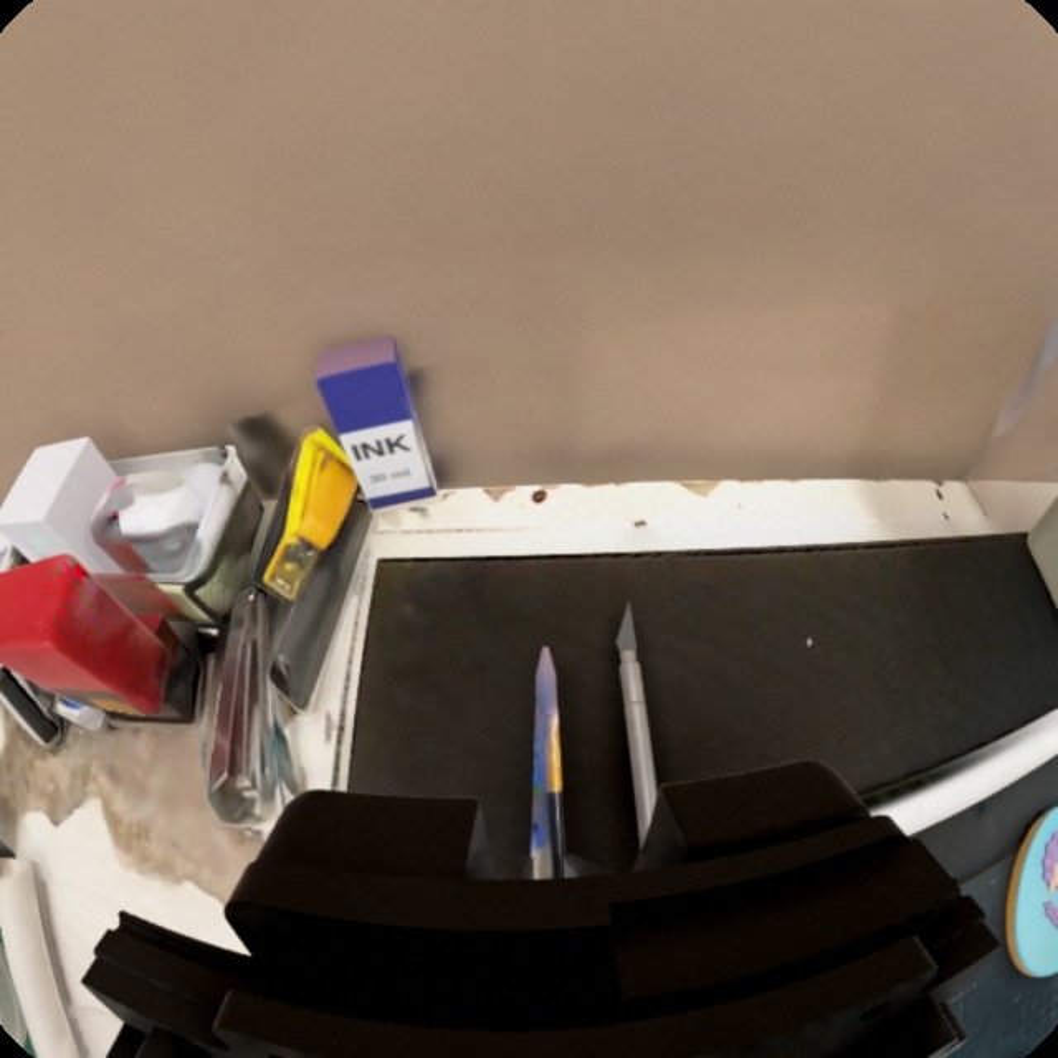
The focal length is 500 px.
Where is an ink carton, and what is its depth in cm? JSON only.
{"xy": [362, 417], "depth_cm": 22.2}
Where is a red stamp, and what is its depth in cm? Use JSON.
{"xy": [121, 673], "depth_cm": 14.8}
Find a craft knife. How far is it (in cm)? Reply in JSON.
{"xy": [637, 721], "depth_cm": 18.0}
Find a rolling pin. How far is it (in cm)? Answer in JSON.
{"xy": [1012, 756], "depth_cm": 13.7}
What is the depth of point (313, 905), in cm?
2.7
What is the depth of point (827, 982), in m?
0.018
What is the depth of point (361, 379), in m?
0.204
